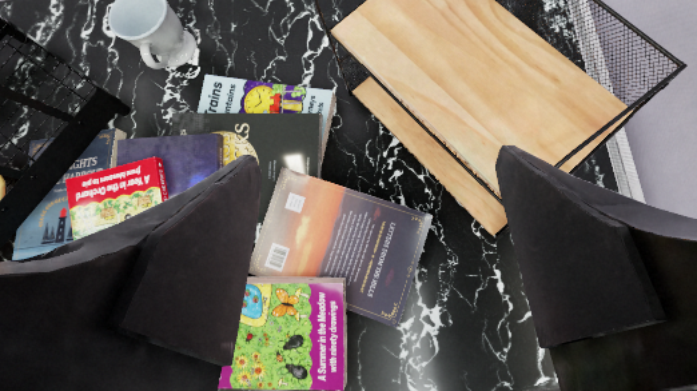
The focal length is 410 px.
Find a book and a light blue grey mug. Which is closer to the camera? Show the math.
Book: at (373, 248), depth ≈ 52.4 cm
Light blue grey mug: at (162, 34), depth ≈ 59.0 cm
Comparison: 52.4 < 59.0
Closer: book
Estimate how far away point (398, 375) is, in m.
0.510
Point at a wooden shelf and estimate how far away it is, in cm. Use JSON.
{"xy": [451, 48], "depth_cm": 43.8}
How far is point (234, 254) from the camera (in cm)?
12.3
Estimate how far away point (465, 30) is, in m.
0.442
